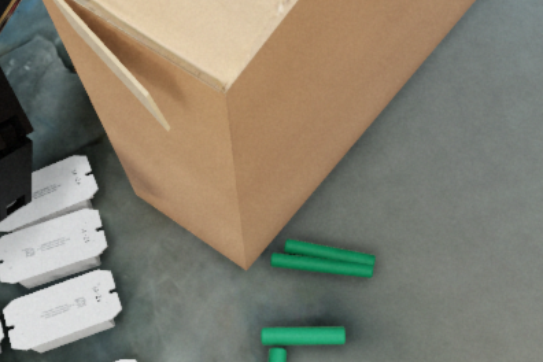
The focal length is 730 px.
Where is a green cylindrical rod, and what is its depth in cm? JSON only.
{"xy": [328, 333], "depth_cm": 50.9}
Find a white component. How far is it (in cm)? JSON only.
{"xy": [76, 242], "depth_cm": 54.2}
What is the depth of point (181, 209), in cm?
51.3
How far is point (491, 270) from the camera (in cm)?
52.3
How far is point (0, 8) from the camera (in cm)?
105.4
